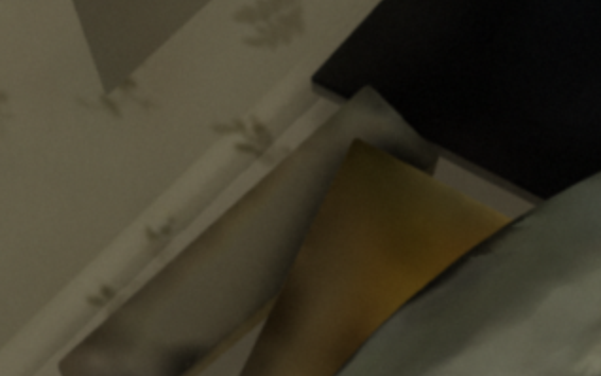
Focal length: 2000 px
Question: Let me know the depth of pixel x=426, y=325. Measure in inches.
Answer: 18.8

Question: Length of the straight line joining pixel x=240, y=220 and pixel x=369, y=144? Measure in inches.
Answer: 1.6

Question: Let me know whether pixel x=240, y=220 is farther from the camera than 30 inches. Reply YES or NO.
Answer: NO

Question: What's the depth to pixel x=462, y=375? Measure in inches.
Answer: 17.8

Question: Tell me the distance from the camera to pixel x=494, y=101. Measure in inches.
Answer: 23.1

Question: What is the distance between the camera and pixel x=443, y=136? Measure in inches.
Answer: 23.0

Question: distance from pixel x=462, y=375 to pixel x=443, y=136? Measure in inches.
Answer: 5.6

